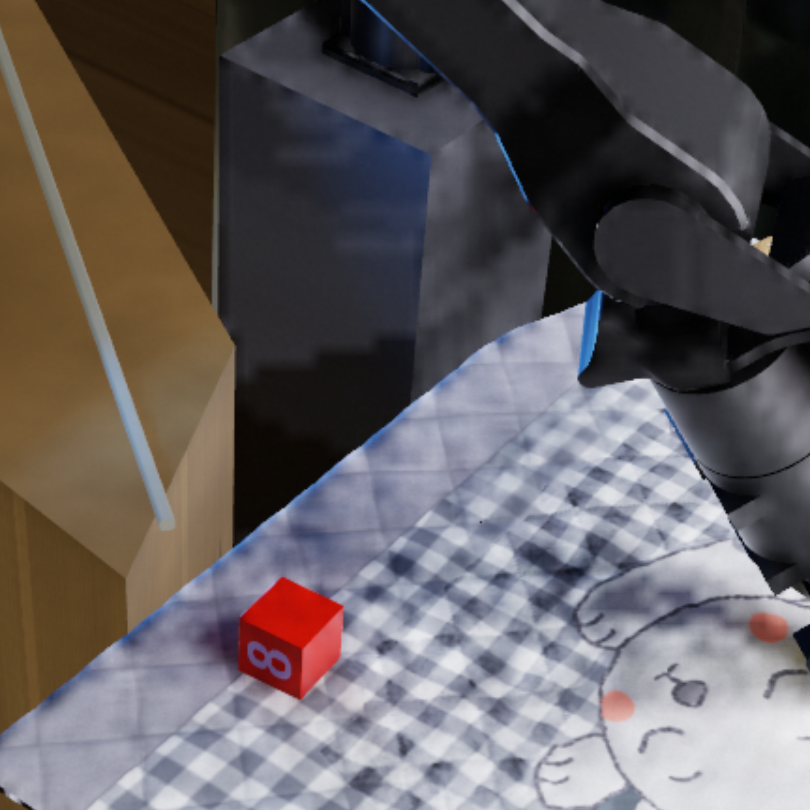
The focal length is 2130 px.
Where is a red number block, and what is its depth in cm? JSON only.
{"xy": [291, 615], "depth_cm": 80.6}
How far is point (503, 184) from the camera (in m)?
1.19
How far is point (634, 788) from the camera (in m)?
0.81
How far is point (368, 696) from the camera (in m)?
0.82
